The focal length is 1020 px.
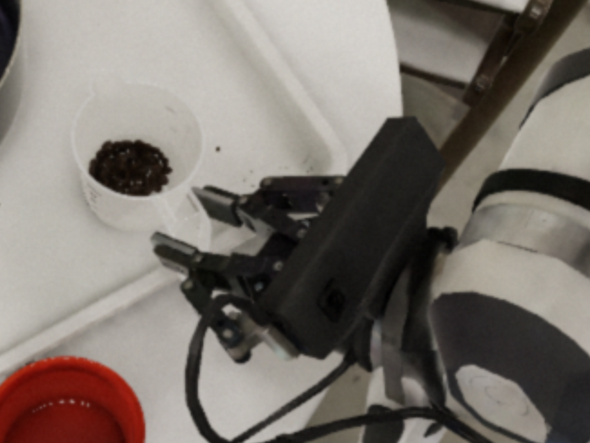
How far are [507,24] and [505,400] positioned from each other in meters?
0.872

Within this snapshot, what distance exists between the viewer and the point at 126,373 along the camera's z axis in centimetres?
69.5

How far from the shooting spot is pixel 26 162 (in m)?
0.730

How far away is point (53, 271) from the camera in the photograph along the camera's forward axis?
70.6 cm

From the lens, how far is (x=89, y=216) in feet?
2.377

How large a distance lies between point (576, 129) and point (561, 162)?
1.8cm

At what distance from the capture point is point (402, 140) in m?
0.517

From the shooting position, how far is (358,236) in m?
0.499

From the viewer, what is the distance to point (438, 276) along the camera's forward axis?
52.9 cm

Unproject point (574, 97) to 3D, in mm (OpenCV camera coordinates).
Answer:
(125, -56, 449)

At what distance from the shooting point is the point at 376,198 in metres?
0.507

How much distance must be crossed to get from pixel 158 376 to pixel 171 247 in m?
0.107

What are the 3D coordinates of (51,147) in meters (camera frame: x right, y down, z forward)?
(-0.171, -0.052, 0.738)

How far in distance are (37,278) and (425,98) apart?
1.107m

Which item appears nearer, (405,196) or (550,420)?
(550,420)

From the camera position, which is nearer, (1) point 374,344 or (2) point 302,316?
(2) point 302,316

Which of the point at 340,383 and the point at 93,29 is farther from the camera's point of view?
the point at 340,383
